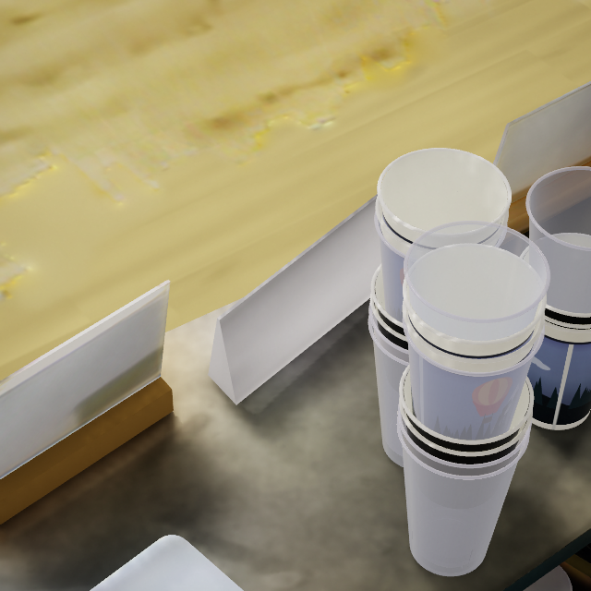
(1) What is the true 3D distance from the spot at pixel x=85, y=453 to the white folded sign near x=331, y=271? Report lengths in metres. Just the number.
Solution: 0.26
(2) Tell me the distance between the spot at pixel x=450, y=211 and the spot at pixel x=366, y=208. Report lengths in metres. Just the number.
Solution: 0.21
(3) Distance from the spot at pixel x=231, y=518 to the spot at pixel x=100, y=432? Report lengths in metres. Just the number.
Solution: 0.12
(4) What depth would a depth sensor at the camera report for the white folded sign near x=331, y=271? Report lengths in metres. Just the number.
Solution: 1.33
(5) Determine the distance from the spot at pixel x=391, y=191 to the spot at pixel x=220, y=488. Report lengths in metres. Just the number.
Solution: 0.28
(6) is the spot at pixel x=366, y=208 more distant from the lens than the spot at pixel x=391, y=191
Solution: yes
